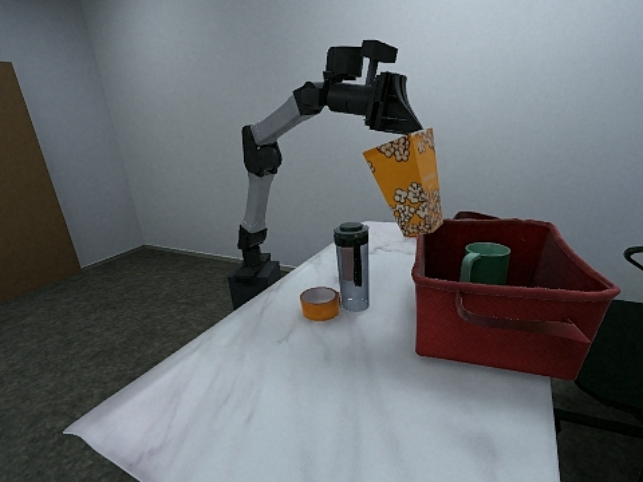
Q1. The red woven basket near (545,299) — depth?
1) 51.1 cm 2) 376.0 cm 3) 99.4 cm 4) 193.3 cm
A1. 1

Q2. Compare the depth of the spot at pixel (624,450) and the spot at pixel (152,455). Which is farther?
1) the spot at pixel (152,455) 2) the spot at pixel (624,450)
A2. 2

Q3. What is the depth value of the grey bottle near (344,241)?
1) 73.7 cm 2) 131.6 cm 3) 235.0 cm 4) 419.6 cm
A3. 1

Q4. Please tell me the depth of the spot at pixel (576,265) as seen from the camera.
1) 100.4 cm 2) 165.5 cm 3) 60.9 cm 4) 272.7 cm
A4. 3

